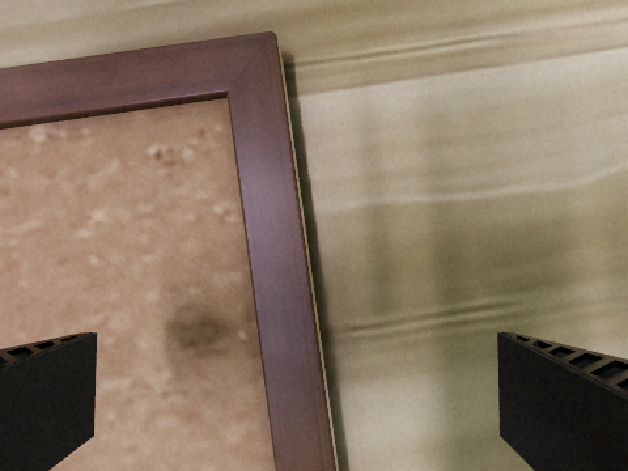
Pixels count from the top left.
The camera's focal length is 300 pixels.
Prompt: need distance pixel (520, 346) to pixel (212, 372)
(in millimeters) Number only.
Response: 114

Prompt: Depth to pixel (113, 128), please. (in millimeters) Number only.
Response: 135

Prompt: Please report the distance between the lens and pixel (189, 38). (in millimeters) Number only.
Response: 151

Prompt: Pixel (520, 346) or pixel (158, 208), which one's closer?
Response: pixel (520, 346)

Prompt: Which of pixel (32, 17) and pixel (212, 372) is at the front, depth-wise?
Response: pixel (212, 372)

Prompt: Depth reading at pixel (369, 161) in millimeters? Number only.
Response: 145

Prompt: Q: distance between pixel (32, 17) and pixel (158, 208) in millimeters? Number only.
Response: 124

